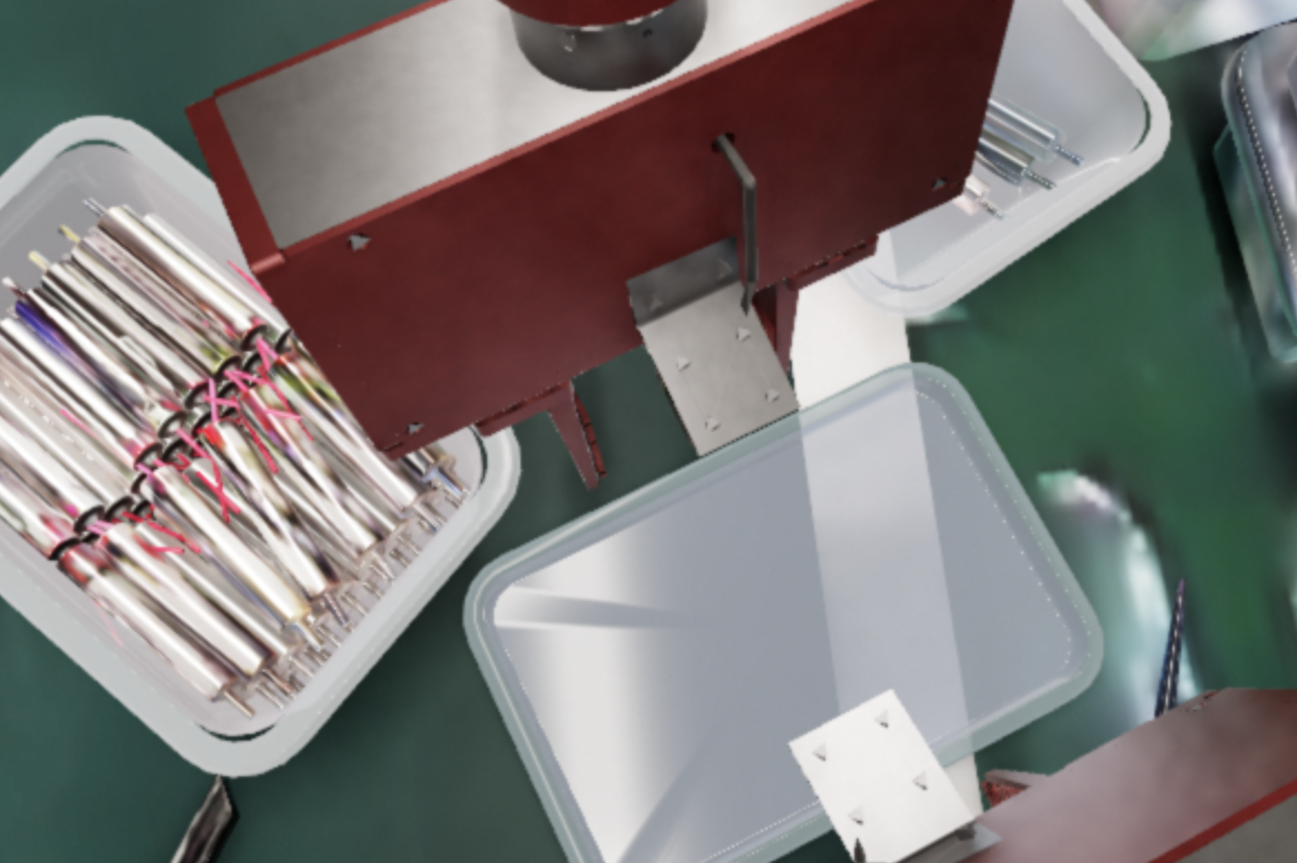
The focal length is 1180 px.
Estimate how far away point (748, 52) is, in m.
0.22
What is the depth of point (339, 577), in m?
0.34
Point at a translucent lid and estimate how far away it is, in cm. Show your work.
Position in the image: (824, 557)
Endpoints: (525, 766), (1036, 510)
Apparent size = √((1036 - 525)² + (766 - 510)²) = 572 px
True size ≈ 17.9 cm
Distance = focal length × true size / apparent size = 1180 × 17.9 / 572 = 36.9 cm
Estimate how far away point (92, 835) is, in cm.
35.8
